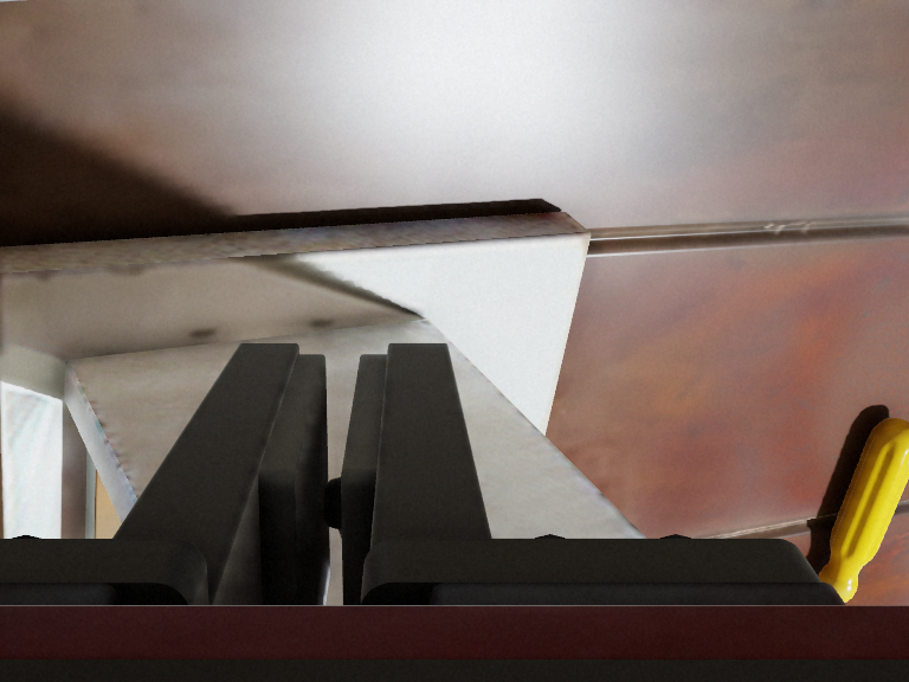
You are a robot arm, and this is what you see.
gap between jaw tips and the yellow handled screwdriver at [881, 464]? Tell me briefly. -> Close to 38.0 cm.
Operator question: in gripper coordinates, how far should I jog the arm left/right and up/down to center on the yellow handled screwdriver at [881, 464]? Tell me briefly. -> Go 18.3 cm right and 12.0 cm down.
